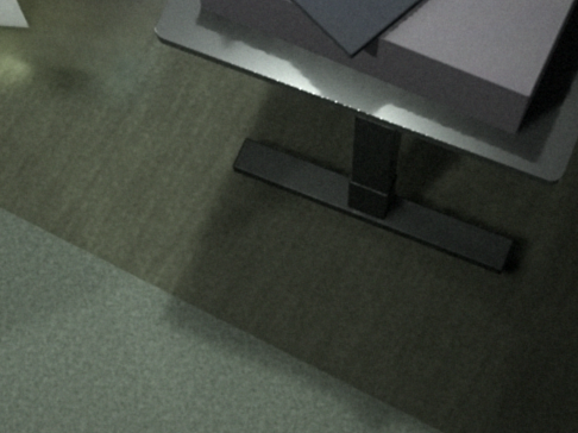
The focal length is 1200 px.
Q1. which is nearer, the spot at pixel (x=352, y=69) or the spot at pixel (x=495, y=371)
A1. the spot at pixel (x=352, y=69)

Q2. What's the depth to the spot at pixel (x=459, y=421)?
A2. 2.36m

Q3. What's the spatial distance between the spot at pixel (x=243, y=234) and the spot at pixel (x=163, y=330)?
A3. 0.26m

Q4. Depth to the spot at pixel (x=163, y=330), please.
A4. 2.43m

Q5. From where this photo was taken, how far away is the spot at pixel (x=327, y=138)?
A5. 2.56m

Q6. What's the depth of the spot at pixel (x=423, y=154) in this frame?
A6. 2.55m

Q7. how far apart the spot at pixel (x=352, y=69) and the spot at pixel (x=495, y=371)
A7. 0.95m

